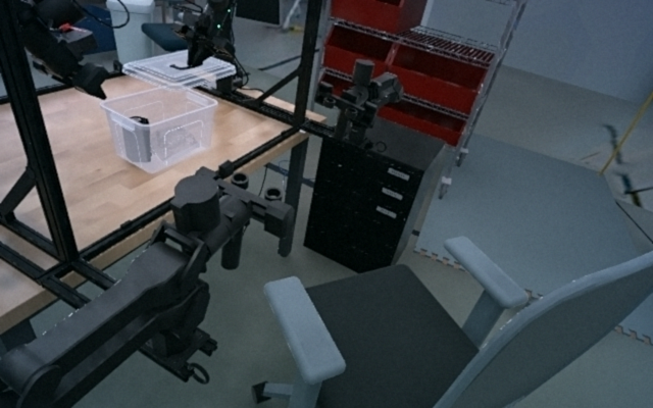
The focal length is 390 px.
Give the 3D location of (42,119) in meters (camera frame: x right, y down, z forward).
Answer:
(-0.423, -0.125, 0.586)

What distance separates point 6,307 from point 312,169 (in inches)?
82.51

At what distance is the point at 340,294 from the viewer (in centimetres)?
116.1

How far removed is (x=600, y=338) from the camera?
30.95 inches

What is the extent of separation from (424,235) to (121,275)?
1560 mm

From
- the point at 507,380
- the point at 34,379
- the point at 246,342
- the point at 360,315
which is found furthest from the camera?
the point at 246,342

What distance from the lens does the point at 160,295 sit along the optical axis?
50.9 cm

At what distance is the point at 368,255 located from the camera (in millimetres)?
1840

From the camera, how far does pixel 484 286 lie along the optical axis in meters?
1.051

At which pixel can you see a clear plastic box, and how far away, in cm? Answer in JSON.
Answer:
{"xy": [191, 122], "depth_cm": 106.6}

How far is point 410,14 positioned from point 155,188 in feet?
7.011

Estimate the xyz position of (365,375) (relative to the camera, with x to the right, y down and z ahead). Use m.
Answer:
(0.096, 0.421, 0.962)

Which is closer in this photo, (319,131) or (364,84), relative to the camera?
(364,84)

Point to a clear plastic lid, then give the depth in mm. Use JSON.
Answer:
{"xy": [176, 67], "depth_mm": 1063}

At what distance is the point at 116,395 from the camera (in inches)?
50.75

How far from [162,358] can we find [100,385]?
0.928m

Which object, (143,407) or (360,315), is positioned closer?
(360,315)

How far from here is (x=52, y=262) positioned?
2.476ft

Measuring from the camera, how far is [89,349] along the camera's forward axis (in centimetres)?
44.2
